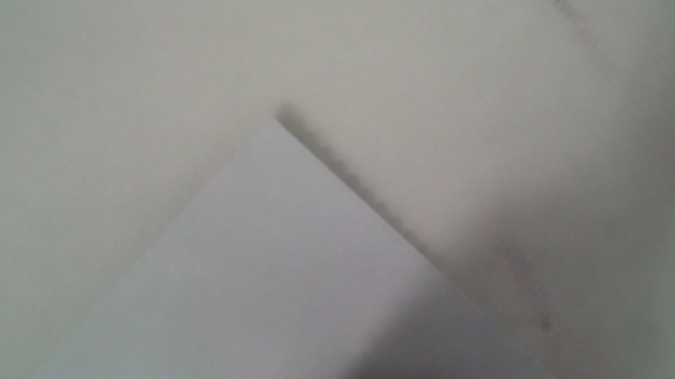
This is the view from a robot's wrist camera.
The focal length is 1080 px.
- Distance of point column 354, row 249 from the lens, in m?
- 0.162 meters
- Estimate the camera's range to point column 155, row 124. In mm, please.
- 165 millimeters
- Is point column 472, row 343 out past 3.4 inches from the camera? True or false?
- true
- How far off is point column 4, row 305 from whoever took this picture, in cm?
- 16.2 centimeters
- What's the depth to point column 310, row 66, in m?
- 0.166 meters
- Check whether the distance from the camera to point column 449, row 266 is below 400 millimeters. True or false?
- true
